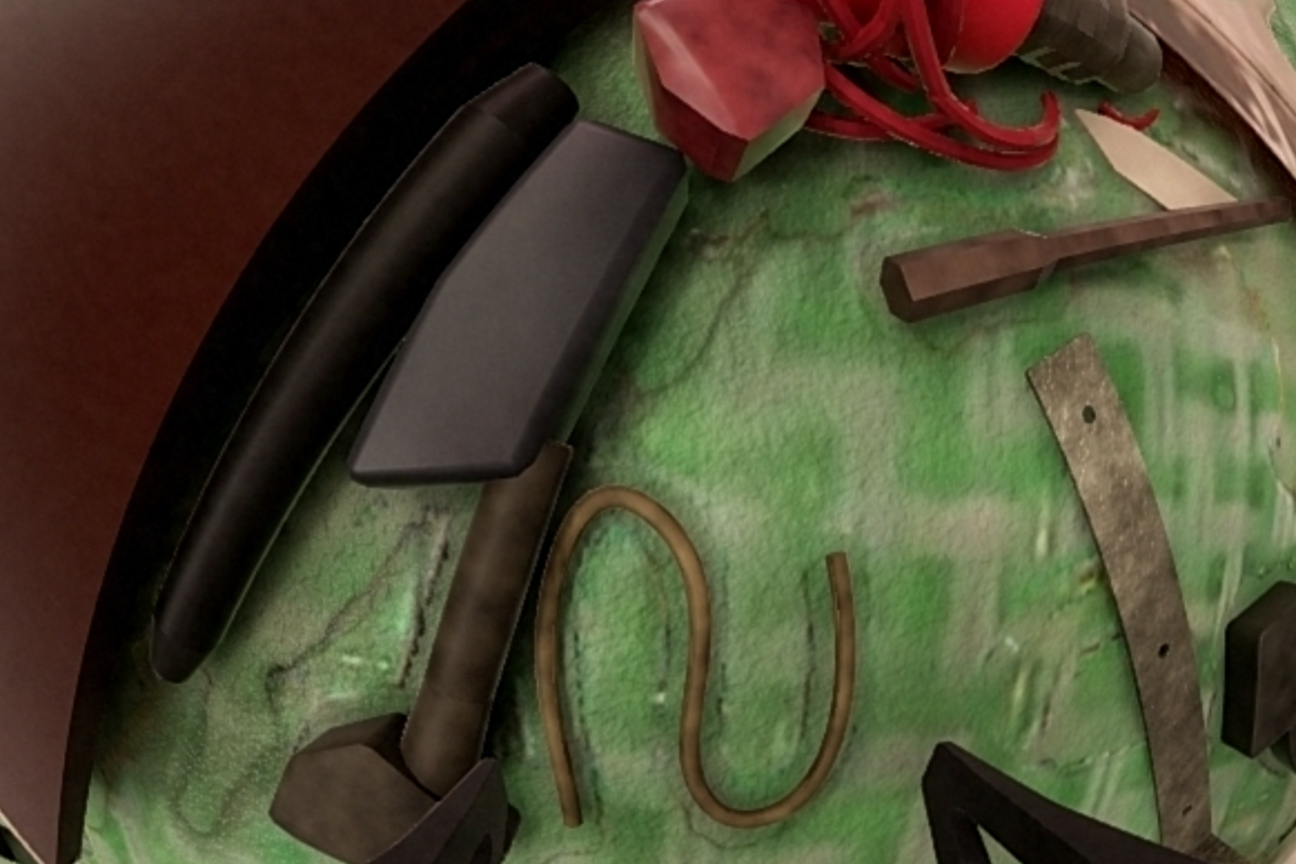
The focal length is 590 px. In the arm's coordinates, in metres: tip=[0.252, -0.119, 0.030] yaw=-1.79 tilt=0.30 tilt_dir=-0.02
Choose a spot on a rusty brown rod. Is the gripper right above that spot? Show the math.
Rusty brown rod: pixel (1027, 257)
Going straight down, the gripper lands at: (717, 714)
Error right in the image ≈ 0.077 m
Error up in the image ≈ 0.113 m
Image right, in the arm's axes = (cos(yaw), sin(yaw)) = (cos(-1.79), sin(-1.79)) = (-0.217, -0.976)
Image up, in the arm's axes = (-sin(yaw), cos(yaw)) = (0.976, -0.217)
Move = error right × image right + error up × image up = 0.077 × (-0.217, -0.976) + 0.113 × (0.976, -0.217) = (0.094, -0.100) m
Goal = tip + move = (0.252, -0.119) + (0.094, -0.100) = (0.346, -0.219) m
Distance to move = √(0.094² + (-0.100)²) = 0.137 m
Lined up (within 0.02 m)? 0.137 ≥ 0.02, so no
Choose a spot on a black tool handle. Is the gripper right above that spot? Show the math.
Black tool handle: pixel (399, 234)
Going straight down, the gripper lands at: (717, 714)
Error right in the image ≈ -0.067 m
Error up in the image ≈ 0.110 m
Image right, in the arm's axes = (cos(yaw), sin(yaw)) = (cos(-1.79), sin(-1.79)) = (-0.217, -0.976)
Image up, in the arm's axes = (-sin(yaw), cos(yaw)) = (0.976, -0.217)
Move = error right × image right + error up × image up = -0.067 × (-0.217, -0.976) + 0.110 × (0.976, -0.217) = (0.122, 0.042) m
Goal = tip + move = (0.252, -0.119) + (0.122, 0.042) = (0.374, -0.077) m
Distance to move = √(0.122² + 0.042²) = 0.129 m
Lined up (within 0.02 m)? 0.129 ≥ 0.02, so no
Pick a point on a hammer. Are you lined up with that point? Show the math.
Hammer: pixel (535, 259)
Going straight down, the gripper lands at: (717, 714)
Error right in the image ≈ -0.038 m
Error up in the image ≈ 0.103 m
Image right, in the arm's axes = (cos(yaw), sin(yaw)) = (cos(-1.79), sin(-1.79)) = (-0.217, -0.976)
Image up, in the arm's axes = (-sin(yaw), cos(yaw)) = (0.976, -0.217)
Move = error right × image right + error up × image up = -0.038 × (-0.217, -0.976) + 0.103 × (0.976, -0.217) = (0.109, 0.015) m
Goal = tip + move = (0.252, -0.119) + (0.109, 0.015) = (0.361, -0.104) m
Distance to move = √(0.109² + 0.015²) = 0.110 m
Lined up (within 0.02 m)? 0.110 ≥ 0.02, so no
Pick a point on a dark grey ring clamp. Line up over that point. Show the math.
Dark grey ring clamp: pixel (1259, 649)
Going straight down, the gripper lands at: (717, 714)
Error right in the image ≈ 0.184 m
Error up in the image ≈ 0.004 m
Image right, in the arm's axes = (cos(yaw), sin(yaw)) = (cos(-1.79), sin(-1.79)) = (-0.217, -0.976)
Image up, in the arm's axes = (-sin(yaw), cos(yaw)) = (0.976, -0.217)
Move = error right × image right + error up × image up = 0.184 × (-0.217, -0.976) + 0.004 × (0.976, -0.217) = (-0.036, -0.180) m
Goal = tip + move = (0.252, -0.119) + (-0.036, -0.180) = (0.216, -0.299) m
Distance to move = √((-0.036)² + (-0.180)²) = 0.184 m
Lined up already (within 0.02 m)? 0.184 ≥ 0.02, so no
